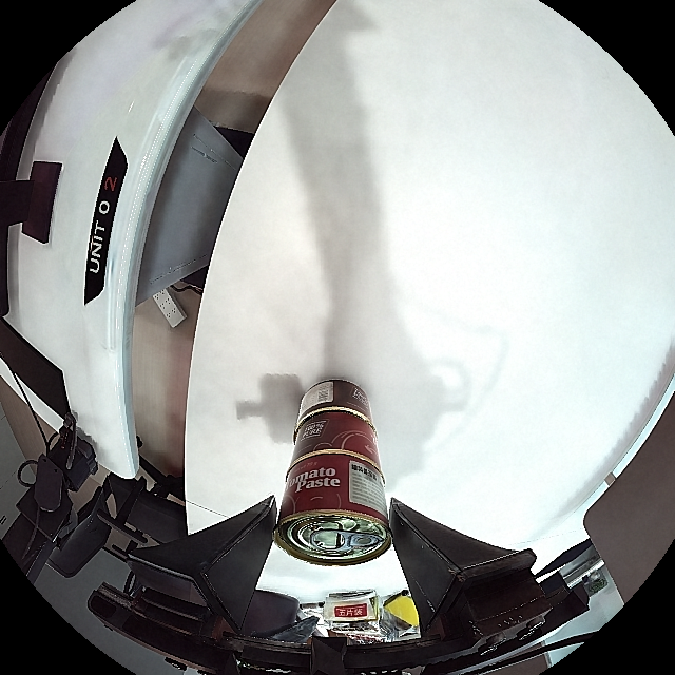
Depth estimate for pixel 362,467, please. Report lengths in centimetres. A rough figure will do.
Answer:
12
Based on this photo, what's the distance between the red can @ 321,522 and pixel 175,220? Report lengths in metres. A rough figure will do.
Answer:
0.52
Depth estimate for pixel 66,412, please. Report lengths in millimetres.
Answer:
214
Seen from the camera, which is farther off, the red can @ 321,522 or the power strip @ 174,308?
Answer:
power strip
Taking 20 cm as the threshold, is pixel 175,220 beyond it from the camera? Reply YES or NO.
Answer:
YES
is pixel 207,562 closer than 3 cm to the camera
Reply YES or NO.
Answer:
NO
